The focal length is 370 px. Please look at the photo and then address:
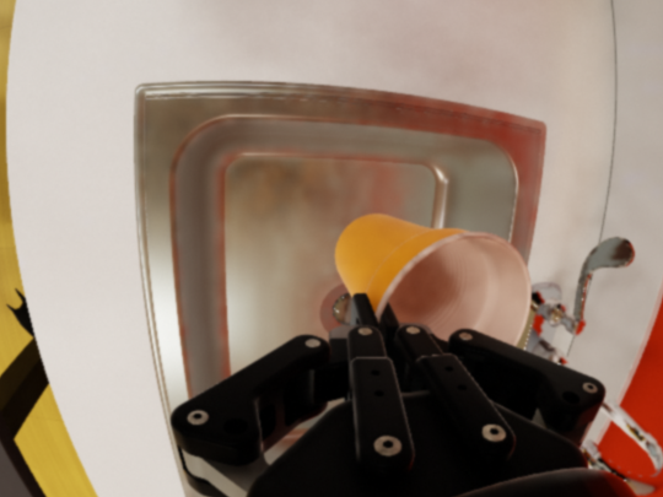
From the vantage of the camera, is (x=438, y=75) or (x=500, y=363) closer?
(x=500, y=363)

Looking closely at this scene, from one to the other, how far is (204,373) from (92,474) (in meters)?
0.200

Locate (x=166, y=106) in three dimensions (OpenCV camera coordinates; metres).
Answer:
(-0.117, -0.103, 0.235)

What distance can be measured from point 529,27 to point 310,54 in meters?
0.220

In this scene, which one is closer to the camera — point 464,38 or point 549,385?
point 549,385

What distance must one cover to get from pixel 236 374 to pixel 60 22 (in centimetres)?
29.4

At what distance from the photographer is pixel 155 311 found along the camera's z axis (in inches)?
10.85

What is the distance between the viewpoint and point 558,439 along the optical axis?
0.242ft

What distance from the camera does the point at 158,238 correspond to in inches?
10.26

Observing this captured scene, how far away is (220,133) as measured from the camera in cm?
29.2

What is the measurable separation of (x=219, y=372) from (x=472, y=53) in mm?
429

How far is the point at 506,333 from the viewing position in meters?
0.178

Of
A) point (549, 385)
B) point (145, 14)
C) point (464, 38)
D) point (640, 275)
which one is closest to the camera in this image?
point (549, 385)

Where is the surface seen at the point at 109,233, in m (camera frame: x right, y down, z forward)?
(-0.171, -0.012, 0.253)

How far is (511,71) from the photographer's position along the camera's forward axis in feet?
0.944

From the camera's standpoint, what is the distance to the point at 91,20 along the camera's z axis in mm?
202

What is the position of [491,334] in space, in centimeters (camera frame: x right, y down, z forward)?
(8.8, 4.6, 18.6)

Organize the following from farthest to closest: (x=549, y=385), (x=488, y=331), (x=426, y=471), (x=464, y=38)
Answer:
1. (x=464, y=38)
2. (x=488, y=331)
3. (x=549, y=385)
4. (x=426, y=471)

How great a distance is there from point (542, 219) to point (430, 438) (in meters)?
0.332

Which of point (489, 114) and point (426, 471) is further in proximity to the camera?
point (489, 114)

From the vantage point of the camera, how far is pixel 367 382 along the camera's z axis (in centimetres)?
9.1

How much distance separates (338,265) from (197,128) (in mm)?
140

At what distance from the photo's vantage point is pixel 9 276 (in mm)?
873
